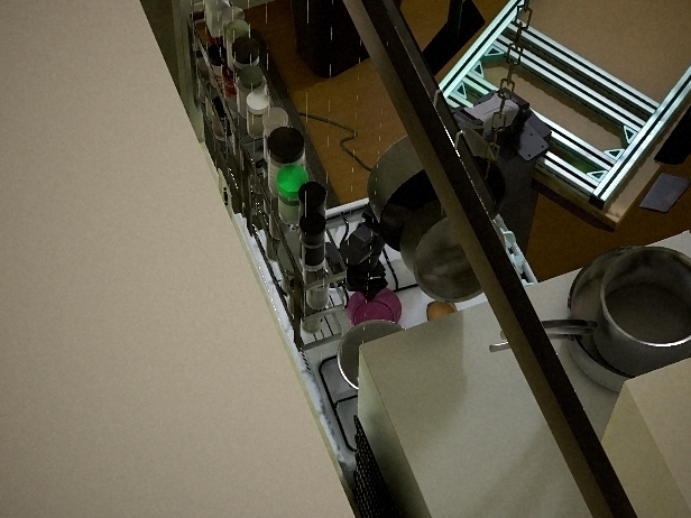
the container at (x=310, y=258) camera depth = 3.1 metres
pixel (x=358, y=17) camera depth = 2.1 metres
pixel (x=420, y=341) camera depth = 3.1 metres
